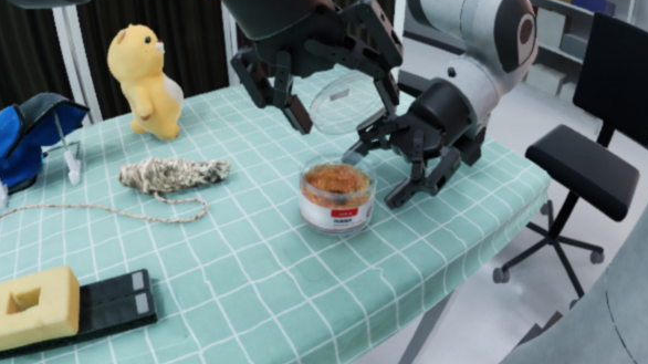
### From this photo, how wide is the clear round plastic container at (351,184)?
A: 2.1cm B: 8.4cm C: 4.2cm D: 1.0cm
B: 8.4cm

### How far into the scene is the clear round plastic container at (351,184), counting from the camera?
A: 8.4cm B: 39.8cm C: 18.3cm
B: 39.8cm

